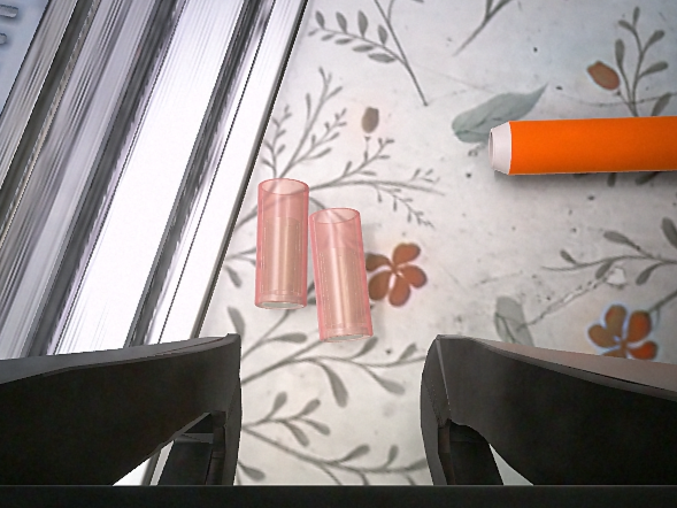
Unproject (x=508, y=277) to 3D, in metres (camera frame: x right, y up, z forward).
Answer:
(0.048, -0.007, 0.184)

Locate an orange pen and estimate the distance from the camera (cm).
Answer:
(654, 143), 17.2 cm

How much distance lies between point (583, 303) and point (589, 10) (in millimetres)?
92

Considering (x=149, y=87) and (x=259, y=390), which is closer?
(x=259, y=390)

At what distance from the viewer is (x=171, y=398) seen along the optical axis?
62 mm

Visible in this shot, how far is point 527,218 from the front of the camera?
0.614 ft

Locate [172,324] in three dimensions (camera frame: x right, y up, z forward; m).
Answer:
(-0.049, -0.021, 0.193)

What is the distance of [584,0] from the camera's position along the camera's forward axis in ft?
0.660

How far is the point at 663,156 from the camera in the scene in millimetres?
173

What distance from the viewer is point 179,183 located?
0.667 feet

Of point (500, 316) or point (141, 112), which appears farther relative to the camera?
point (141, 112)

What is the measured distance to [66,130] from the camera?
0.212 metres

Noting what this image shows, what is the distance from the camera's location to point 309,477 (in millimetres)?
177

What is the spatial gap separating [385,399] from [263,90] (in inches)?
4.11

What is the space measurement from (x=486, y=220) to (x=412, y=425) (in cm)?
6.2

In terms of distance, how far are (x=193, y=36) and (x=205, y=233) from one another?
2.71 inches

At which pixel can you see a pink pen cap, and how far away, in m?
[331, 287], 0.173 m

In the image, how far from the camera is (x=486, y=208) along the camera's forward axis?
189mm

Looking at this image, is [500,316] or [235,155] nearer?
[500,316]
